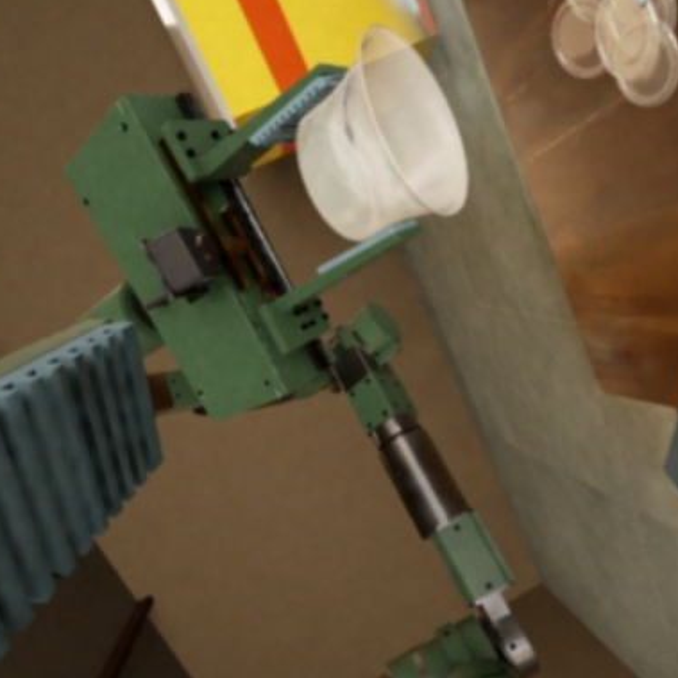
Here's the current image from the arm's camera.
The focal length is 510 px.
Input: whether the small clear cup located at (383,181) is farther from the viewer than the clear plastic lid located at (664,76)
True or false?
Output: False.
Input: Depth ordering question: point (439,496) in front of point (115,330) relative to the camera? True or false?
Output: False.
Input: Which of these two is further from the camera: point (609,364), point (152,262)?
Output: Comparing point (609,364) with point (152,262), the object at greater depth is point (609,364).
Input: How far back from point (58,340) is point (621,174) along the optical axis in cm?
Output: Subtracting the depth of point (58,340) from that of point (621,174) gives 44.9 cm.
